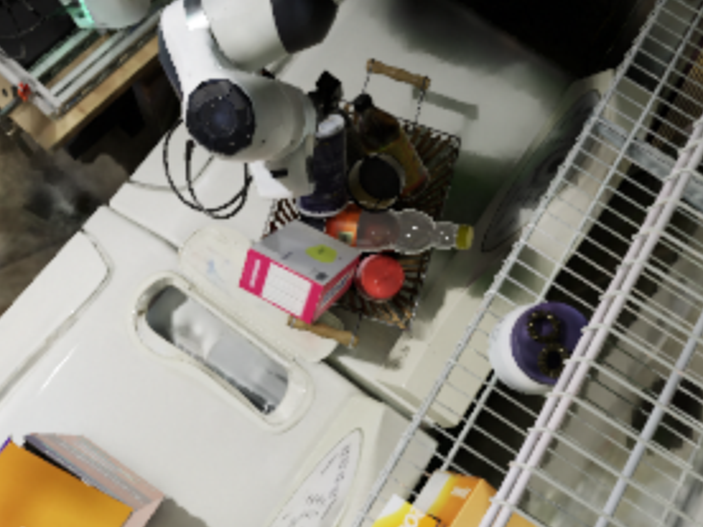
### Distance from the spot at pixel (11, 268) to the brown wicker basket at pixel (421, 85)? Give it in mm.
Roughly 1428 mm

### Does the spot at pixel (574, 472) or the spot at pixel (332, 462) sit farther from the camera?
The spot at pixel (574, 472)

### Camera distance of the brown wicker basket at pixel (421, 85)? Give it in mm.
Roughly 1105 mm

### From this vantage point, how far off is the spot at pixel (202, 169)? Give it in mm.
Roughly 1176 mm

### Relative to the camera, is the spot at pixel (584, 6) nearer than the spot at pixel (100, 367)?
No

